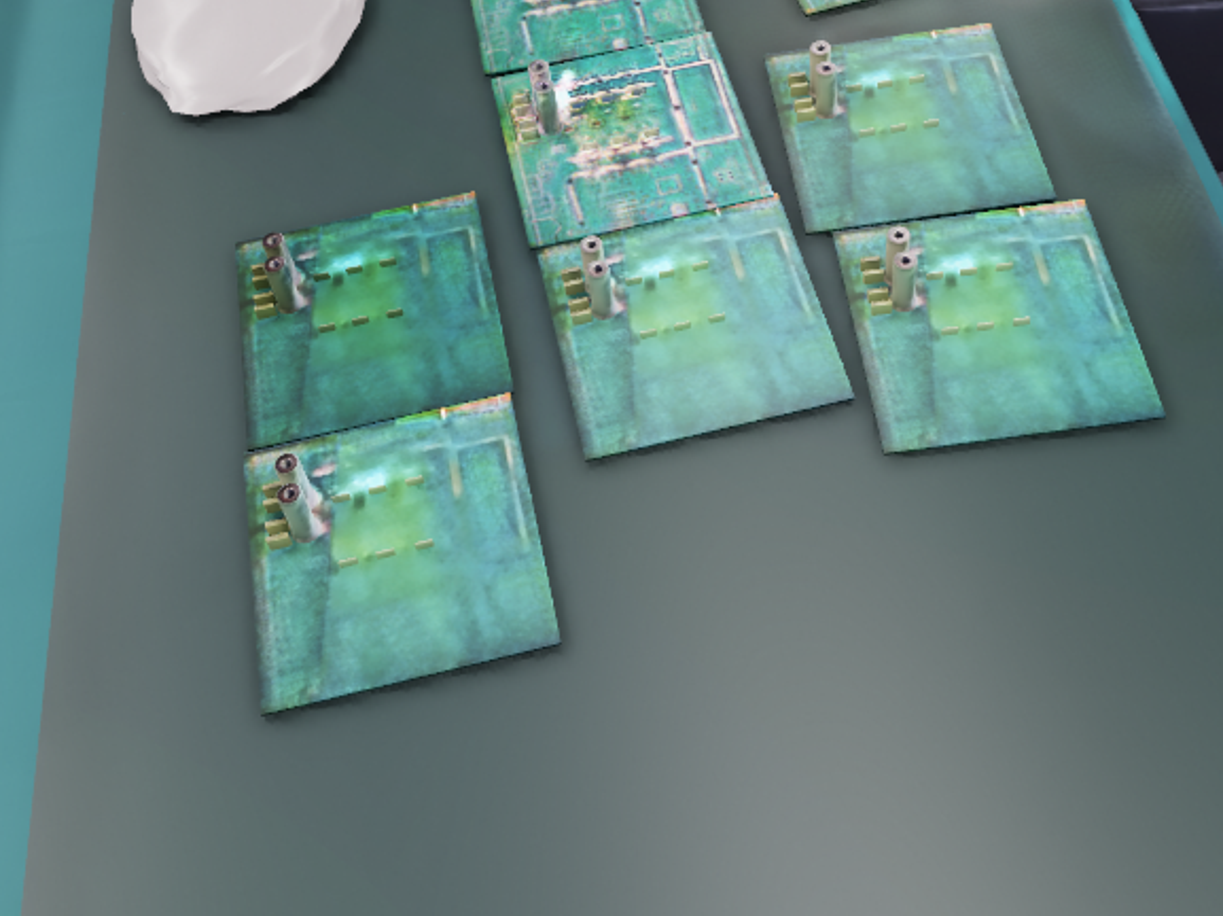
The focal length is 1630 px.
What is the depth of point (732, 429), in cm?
72.4
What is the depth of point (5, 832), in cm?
63.5
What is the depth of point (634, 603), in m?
0.673
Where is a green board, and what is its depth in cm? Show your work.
Position in the image: (348, 588)
Opposite edges: (252, 584), (535, 520)
Size in pixels = sqrt((535 - 252)^2 + (584 - 520)^2) = 290 px
True size ≈ 12.2 cm
Depth = focal length * true size / size in pixels = 1630 * 12.2 / 290 = 68.6 cm
